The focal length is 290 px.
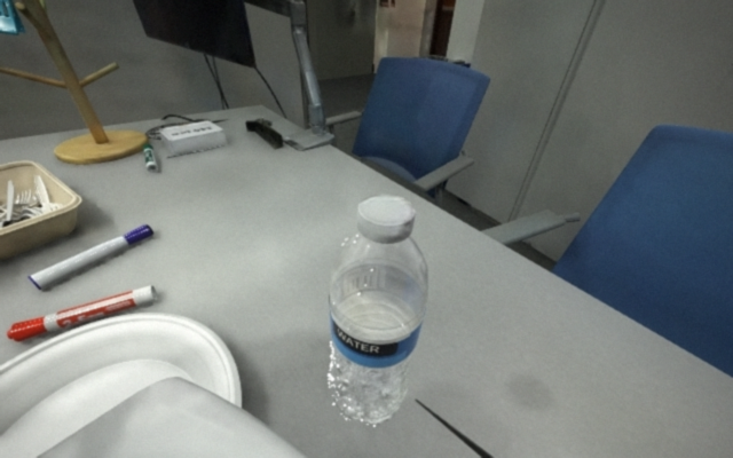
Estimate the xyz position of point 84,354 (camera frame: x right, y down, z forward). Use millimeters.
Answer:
(-256, 114, 268)

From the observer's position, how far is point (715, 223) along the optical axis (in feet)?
1.54

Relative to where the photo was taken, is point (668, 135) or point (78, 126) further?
point (78, 126)

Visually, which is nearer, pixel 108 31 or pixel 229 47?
pixel 229 47

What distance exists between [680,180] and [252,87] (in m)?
1.58

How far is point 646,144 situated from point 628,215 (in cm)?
13.0

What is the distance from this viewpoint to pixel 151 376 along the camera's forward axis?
0.881 feet

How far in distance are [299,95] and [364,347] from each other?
1.71 meters

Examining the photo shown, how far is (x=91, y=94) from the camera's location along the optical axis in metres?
1.12

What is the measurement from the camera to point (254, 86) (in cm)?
146.5

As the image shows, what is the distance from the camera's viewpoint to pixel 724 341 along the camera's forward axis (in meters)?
0.46

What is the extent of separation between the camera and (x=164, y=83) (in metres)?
1.24

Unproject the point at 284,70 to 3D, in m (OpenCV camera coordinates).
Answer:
(-0.421, -0.816, 1.517)

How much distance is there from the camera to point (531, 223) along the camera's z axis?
1.979 feet

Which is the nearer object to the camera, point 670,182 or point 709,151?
point 709,151

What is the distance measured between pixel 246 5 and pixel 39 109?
2.882 ft

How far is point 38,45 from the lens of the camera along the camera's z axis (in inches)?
38.69
